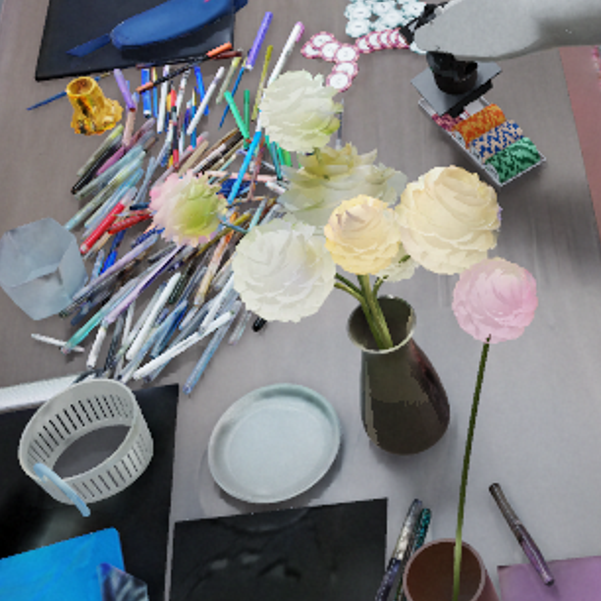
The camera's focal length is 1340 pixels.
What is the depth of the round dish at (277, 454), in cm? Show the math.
Physical span ~ 15.6 cm
Edge pixels: (226, 491), (321, 396)
Apparent span = sqrt((321 - 226)**2 + (491 - 396)**2) = 134 px
Distance from the camera = focal length * physical span / apparent span = 1340 * 15.6 / 134 = 156.0 cm
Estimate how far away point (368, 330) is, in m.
1.473
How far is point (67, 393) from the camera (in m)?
1.563
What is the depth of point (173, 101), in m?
1.979
